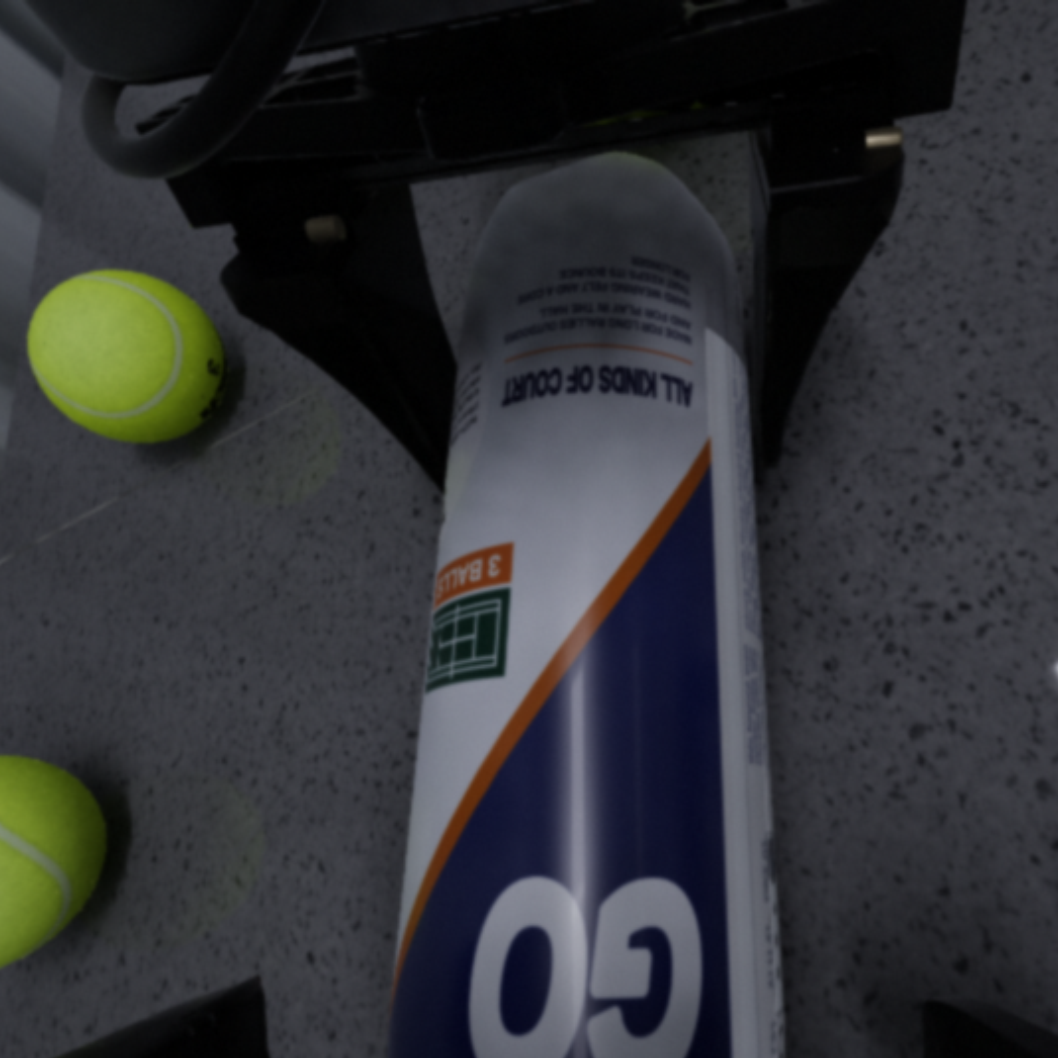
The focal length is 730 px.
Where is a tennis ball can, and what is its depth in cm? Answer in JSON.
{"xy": [544, 825], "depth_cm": 11.8}
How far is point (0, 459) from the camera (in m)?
0.390
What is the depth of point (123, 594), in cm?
30.5
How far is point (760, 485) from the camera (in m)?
0.204
